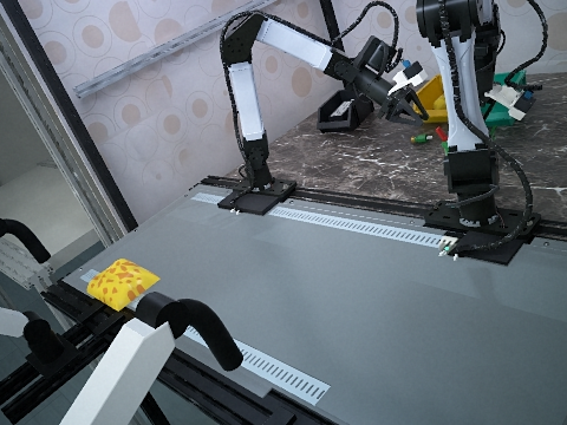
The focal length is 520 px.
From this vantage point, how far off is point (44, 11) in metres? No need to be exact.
1.3 m
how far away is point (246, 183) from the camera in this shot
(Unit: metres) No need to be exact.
1.5 m
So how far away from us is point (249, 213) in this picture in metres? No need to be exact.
1.3 m
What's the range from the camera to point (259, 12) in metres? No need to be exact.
1.2 m
